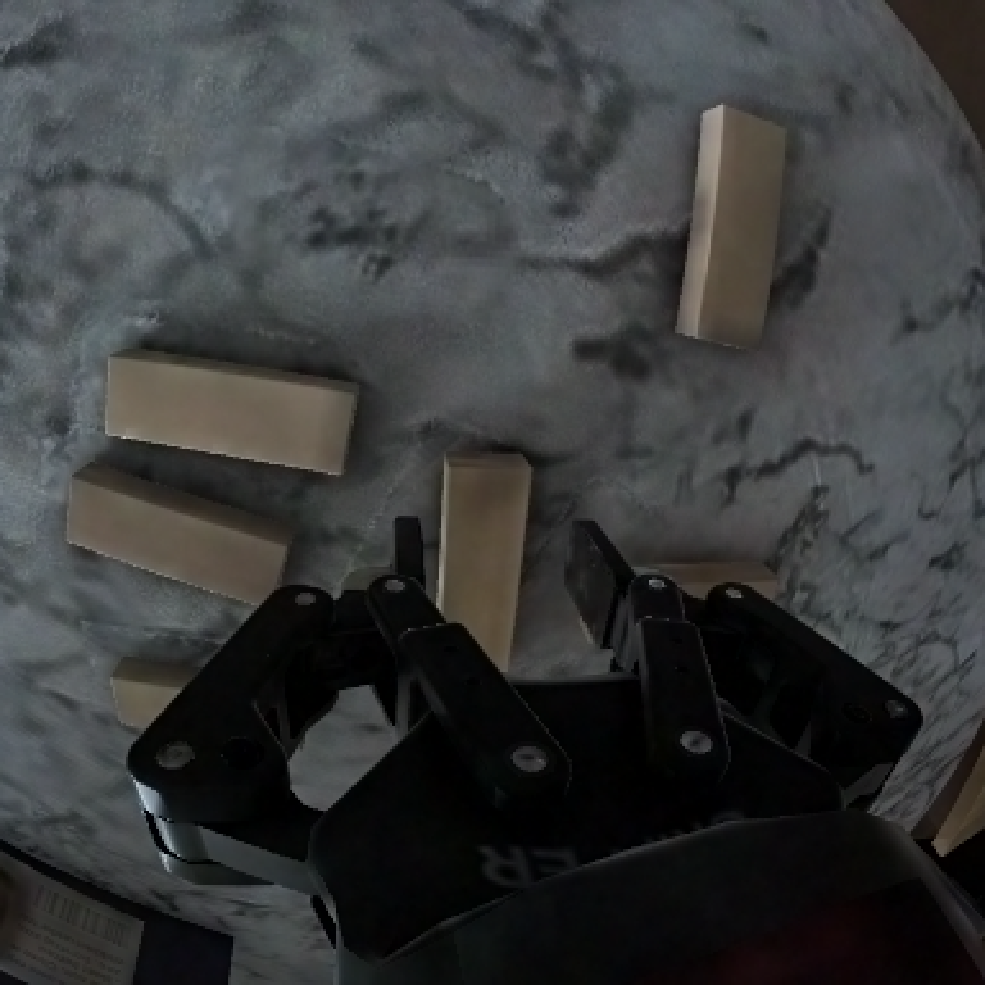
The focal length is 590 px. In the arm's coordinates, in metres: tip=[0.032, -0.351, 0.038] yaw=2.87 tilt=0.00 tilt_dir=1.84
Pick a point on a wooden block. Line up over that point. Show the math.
Wooden block: at (473, 586)
Where the gripper would land: (489, 536)
Error right in the picture ≈ -0.004 m
Error up in the picture ≈ -0.018 m
Picture right, in the arm's axes = (cos(yaw), sin(yaw)) = (cos(2.87), sin(2.87)) = (-0.963, 0.268)
Picture up, in the arm's axes = (-sin(yaw), cos(yaw)) = (-0.268, -0.963)
Move = error right · picture right + error up · picture up = -0.004 · (-0.963, 0.268) + (-0.018) · (-0.268, -0.963) = (0.009, 0.016) m
Goal = tip + move = (0.032, -0.351) + (0.009, 0.016) = (0.041, -0.335) m
Distance to move = √(0.009² + 0.016²) = 0.018 m
Lined up before the move (within 0.02 m)? 0.018 < 0.02, so yes
